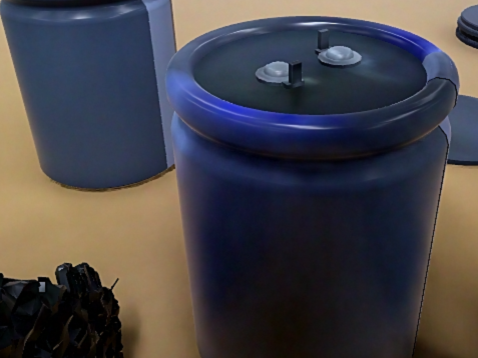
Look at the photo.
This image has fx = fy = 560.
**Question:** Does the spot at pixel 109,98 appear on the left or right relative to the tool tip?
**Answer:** left

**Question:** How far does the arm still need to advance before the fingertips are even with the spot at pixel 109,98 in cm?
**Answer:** 3.7 cm

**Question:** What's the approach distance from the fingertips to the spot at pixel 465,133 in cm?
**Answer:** 6.7 cm

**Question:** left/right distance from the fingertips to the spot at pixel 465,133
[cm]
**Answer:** 4.8 cm right

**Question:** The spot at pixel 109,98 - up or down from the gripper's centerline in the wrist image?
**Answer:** up

